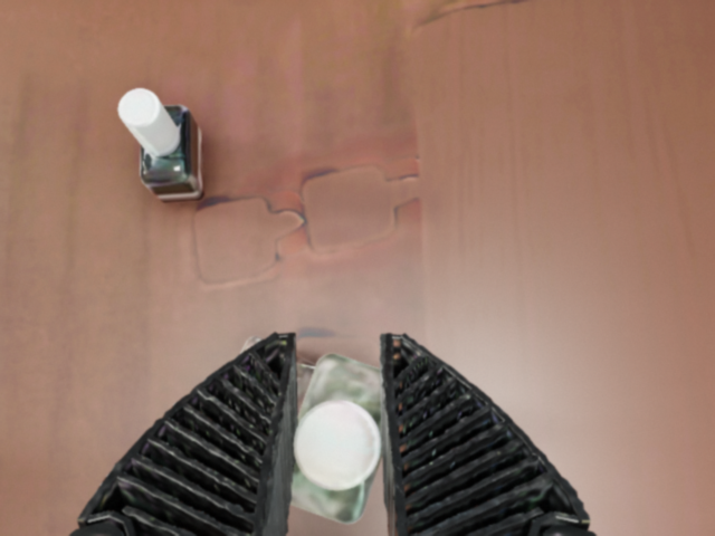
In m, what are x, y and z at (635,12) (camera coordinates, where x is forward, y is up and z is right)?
(0.338, 0.126, 0.137)

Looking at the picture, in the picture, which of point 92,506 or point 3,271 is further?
point 3,271

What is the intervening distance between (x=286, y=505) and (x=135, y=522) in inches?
1.17

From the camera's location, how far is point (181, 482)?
3.84 inches

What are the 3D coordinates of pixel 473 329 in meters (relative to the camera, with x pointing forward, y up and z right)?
(0.305, -0.028, 0.052)

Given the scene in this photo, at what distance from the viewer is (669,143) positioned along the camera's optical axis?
0.324 meters

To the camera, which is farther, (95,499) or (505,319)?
(505,319)

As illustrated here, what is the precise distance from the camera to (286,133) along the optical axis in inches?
12.80

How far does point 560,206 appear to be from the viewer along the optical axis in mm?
317

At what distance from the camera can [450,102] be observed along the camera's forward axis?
328 millimetres

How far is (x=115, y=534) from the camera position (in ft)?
0.298

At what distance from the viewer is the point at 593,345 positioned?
0.304m

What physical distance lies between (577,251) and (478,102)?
0.085 meters

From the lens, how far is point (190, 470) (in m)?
0.101

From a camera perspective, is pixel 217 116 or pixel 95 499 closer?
pixel 95 499

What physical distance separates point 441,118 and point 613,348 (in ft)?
0.433

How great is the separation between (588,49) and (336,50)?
0.123 metres
